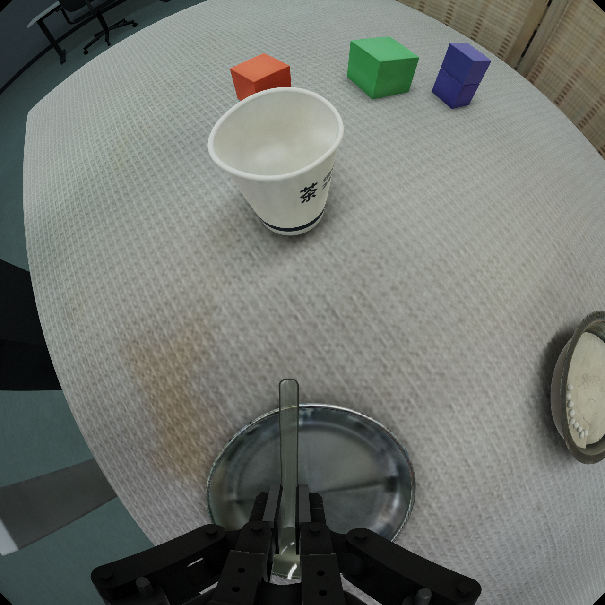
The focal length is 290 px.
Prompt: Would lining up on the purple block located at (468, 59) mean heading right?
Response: Yes.

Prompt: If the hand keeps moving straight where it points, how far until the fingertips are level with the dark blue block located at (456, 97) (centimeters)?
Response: ~7.1 cm.

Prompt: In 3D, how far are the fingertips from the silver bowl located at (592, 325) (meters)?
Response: ~0.279 m.

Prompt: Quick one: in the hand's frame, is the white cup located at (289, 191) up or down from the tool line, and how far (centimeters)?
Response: Up: 17.0 cm.

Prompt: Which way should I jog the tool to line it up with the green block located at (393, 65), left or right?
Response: Right.

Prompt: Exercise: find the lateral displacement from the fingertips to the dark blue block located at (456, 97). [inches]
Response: Right: 6.9 in.

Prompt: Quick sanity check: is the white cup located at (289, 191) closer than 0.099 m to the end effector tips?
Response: No.

